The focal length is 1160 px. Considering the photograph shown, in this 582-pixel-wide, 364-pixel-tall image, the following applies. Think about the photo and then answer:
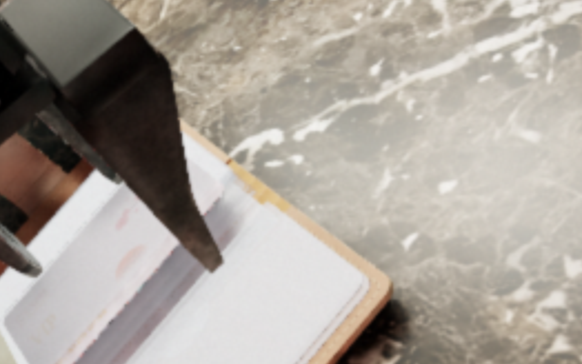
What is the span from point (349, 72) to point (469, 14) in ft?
0.149

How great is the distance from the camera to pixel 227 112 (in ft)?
1.376

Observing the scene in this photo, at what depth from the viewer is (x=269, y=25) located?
0.432 meters

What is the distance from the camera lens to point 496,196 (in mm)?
341

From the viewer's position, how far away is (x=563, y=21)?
36.2 cm

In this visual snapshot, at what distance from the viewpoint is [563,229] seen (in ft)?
1.063

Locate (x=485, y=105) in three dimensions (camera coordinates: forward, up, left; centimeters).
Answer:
(36.1, 2.4, -6.1)

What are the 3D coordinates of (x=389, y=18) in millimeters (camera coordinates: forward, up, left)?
(402, 57, -34)

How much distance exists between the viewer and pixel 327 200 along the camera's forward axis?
0.374 m

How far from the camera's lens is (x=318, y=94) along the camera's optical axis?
1.315 ft

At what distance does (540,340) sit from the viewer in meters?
0.310
